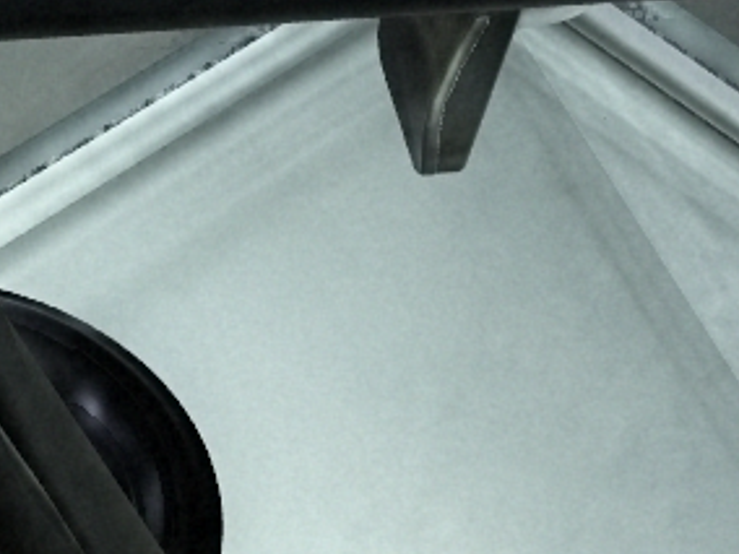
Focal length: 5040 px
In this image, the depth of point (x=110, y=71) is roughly 74.8cm.
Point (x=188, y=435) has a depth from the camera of 67.9cm.
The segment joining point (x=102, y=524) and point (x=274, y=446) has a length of 40.8cm.
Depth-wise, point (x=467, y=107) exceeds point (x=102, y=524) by 28.9cm.
